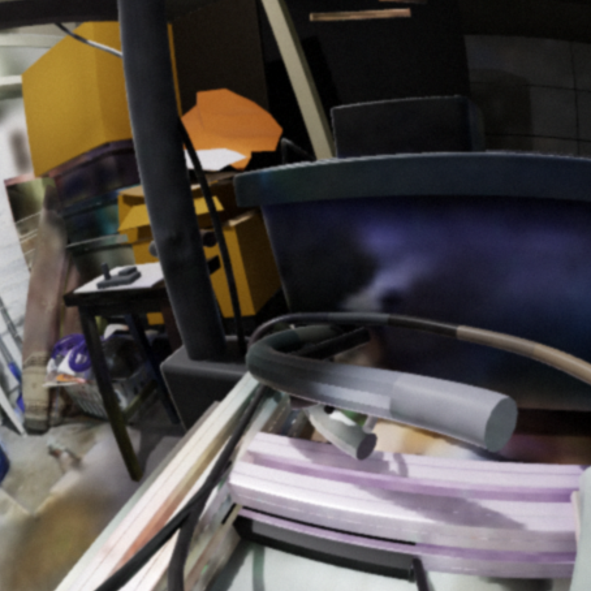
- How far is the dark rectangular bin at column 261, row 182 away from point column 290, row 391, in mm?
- Approximately 119 mm.
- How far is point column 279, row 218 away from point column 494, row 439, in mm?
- Approximately 172 mm.
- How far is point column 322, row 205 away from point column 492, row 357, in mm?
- Approximately 136 mm.
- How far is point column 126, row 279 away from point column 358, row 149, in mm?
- Approximately 776 mm.
